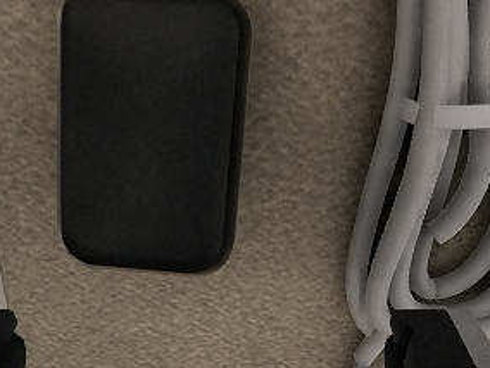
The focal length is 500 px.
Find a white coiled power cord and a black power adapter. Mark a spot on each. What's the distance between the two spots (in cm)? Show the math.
White coiled power cord: pixel (449, 109), depth ≈ 13.2 cm
Black power adapter: pixel (128, 94), depth ≈ 12.2 cm
Offset across the image ≈ 8.3 cm
Depth offset = 13.2 - 12.2 = 1.0 cm
Distance = √(offset across the image² + depth offset²) = √(8.3² + 1.0²) = 8.4 cm
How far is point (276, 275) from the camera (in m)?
0.192
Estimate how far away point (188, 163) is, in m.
0.125
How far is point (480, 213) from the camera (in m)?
0.175
